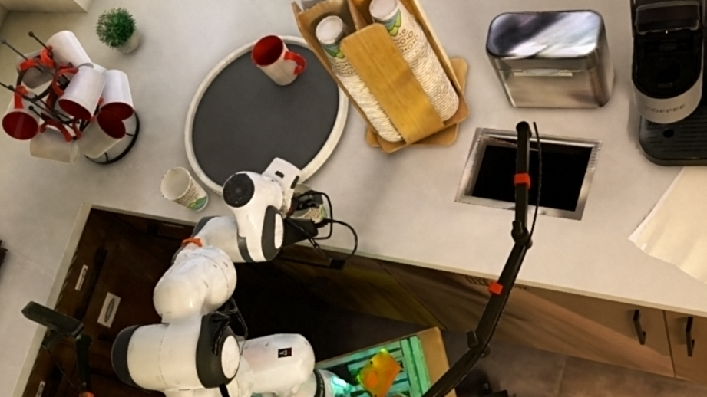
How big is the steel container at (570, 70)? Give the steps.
Actual span ≈ 25.7 cm
Edges: (488, 59), (611, 59)
Span in the image = 611 − 488 = 123 px
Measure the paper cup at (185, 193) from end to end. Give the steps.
Actual span ≈ 12.9 cm
Edges: (165, 173), (201, 209)
Span in the image = √((201 − 165)² + (209 − 173)²) = 51 px
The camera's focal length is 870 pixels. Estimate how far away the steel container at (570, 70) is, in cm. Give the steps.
Depth = focal length × actual span ÷ span in the image = 870 × 25.7 ÷ 123 = 181.8 cm
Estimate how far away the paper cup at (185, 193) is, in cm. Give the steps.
Depth = focal length × actual span ÷ span in the image = 870 × 12.9 ÷ 51 = 220.1 cm
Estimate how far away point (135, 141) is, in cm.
243.1
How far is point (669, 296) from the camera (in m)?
1.737
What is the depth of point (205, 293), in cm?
145.6
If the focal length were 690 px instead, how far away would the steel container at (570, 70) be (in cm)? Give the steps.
Depth = focal length × actual span ÷ span in the image = 690 × 25.7 ÷ 123 = 144.2 cm
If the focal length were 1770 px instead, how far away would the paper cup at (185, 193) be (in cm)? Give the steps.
Depth = focal length × actual span ÷ span in the image = 1770 × 12.9 ÷ 51 = 447.7 cm
